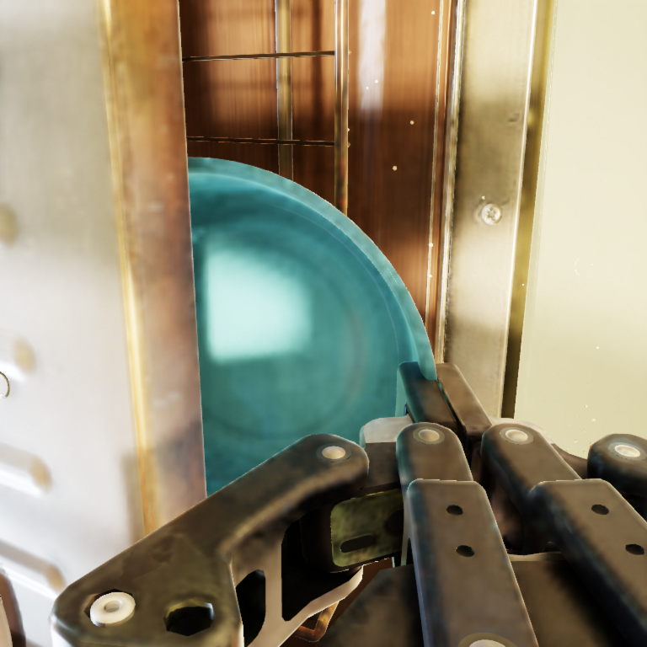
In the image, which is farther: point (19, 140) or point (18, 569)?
point (18, 569)

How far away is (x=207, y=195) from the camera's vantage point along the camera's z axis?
187 millimetres

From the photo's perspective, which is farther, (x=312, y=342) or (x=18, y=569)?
(x=312, y=342)

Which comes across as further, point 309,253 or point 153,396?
point 309,253

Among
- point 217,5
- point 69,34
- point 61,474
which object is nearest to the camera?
point 69,34

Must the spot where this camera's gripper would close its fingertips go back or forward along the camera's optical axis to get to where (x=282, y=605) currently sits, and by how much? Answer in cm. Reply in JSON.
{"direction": "back", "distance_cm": 5.7}

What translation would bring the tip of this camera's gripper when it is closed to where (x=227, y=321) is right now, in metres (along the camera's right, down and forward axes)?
(-0.054, -0.020, 0.034)

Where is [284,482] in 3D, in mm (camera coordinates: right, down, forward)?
(-6, 26, 110)

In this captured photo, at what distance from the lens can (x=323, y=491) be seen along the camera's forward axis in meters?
0.11

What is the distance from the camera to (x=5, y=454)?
0.16 meters

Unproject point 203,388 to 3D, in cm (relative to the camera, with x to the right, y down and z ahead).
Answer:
(-3.8, 2.1, 21.6)

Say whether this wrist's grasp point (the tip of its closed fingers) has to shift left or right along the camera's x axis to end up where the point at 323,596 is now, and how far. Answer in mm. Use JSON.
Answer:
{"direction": "left", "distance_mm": 24}

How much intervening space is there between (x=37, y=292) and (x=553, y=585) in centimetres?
10.7

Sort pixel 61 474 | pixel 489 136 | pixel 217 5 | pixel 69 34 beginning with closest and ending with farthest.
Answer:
pixel 69 34, pixel 61 474, pixel 489 136, pixel 217 5

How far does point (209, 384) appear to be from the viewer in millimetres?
215

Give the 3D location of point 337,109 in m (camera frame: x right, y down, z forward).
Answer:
(0.004, -0.066, 0.208)

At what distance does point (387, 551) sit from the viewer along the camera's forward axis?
0.12m

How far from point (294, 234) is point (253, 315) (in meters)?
0.03

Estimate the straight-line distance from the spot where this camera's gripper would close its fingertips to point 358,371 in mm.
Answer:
31

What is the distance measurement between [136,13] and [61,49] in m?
0.01

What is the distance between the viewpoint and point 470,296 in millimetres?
286

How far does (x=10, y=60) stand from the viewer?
12.3 cm

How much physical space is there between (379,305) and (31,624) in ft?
0.40

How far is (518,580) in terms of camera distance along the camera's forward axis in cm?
9.3

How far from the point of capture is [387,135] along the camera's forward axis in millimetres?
284

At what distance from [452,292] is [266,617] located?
0.20 m

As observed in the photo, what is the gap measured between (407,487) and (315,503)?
15 millimetres
